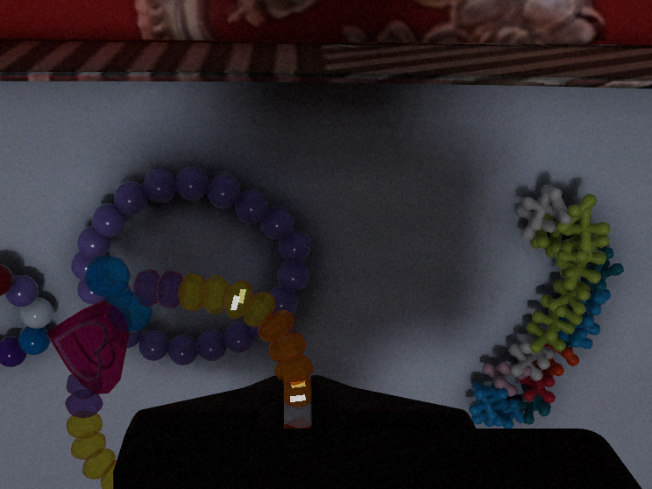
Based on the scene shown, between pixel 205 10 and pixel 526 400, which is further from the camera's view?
pixel 526 400

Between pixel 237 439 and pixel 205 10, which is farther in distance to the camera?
pixel 205 10

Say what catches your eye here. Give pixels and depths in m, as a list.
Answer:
- purple bead bracelet (101, 241): 0.233 m
- multicolour knobbly bracelet (538, 224): 0.238 m
- orange bead bracelet (86, 348): 0.189 m

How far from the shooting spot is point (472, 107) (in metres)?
0.23

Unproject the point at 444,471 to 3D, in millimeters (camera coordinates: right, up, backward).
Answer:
(16, -31, -111)

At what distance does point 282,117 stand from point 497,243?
78 mm

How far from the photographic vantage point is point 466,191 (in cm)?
24.5

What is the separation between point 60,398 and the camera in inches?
10.90

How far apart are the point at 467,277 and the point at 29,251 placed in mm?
137

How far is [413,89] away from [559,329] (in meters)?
0.09

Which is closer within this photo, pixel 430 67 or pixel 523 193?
pixel 430 67

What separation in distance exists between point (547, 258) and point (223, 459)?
0.560 feet

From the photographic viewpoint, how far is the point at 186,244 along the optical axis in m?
0.25

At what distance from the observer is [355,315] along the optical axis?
26.6 cm

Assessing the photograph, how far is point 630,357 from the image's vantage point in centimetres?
27.9

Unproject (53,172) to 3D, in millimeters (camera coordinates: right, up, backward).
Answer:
(-80, 21, -236)

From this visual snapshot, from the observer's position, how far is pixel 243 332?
0.25m

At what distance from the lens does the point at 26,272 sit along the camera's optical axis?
0.25 meters
